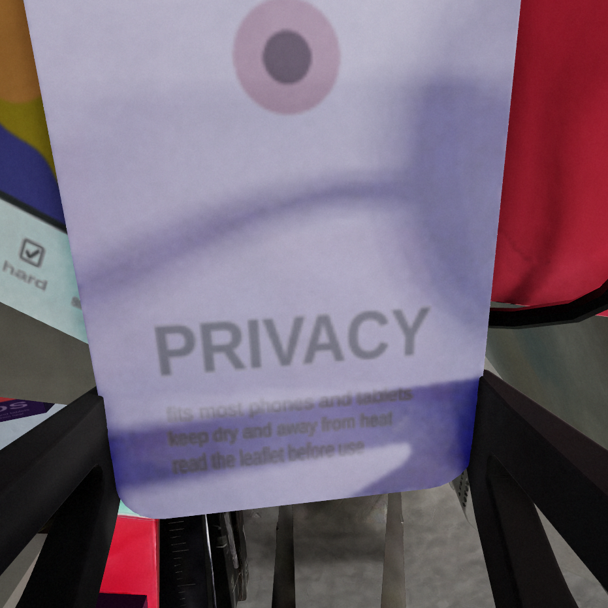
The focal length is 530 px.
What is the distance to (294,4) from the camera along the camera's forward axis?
70 millimetres

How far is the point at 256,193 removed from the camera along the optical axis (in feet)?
0.256

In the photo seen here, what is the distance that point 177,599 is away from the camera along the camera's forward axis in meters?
1.204

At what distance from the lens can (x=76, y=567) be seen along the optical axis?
0.265 ft

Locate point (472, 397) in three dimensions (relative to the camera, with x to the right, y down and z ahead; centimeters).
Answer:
(2.9, 1.6, 9.0)

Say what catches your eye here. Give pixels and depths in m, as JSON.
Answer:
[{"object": "black cord", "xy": [590, 300], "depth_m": 0.093}]

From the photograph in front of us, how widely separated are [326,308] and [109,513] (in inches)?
2.01

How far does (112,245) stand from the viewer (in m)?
0.080

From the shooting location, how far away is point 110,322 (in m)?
0.084

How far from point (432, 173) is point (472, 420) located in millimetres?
43

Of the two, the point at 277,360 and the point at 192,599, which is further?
the point at 192,599

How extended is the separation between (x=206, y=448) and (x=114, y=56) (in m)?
0.062

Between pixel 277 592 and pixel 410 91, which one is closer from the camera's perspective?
pixel 410 91

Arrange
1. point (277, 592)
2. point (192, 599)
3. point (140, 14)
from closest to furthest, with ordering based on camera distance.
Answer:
point (140, 14)
point (277, 592)
point (192, 599)

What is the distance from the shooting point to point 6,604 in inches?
22.93

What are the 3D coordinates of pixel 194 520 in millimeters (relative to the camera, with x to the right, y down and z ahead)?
(-234, 462, 1132)

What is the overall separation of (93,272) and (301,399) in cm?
3.9

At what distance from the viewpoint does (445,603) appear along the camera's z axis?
1516mm
